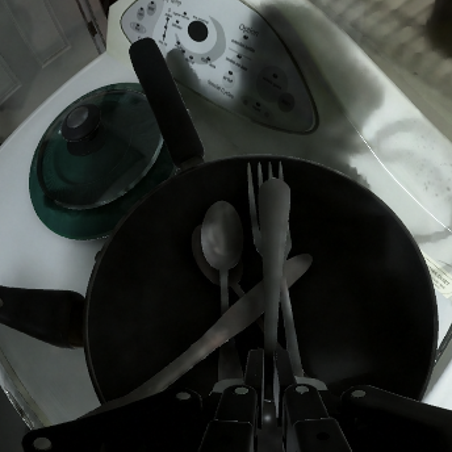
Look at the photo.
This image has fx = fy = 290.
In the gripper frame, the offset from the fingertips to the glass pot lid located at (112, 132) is 7.0 inches to the left, 7.0 inches up and 6.1 inches forward.
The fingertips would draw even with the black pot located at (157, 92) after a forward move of 2.7 inches.
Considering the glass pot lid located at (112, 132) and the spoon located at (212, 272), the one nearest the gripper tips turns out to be the spoon.
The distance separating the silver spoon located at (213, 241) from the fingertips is 3.8 inches.
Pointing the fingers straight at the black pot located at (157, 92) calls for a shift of 3.5 inches to the left and 7.0 inches up.
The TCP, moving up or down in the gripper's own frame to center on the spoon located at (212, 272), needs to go 1.6 inches up.
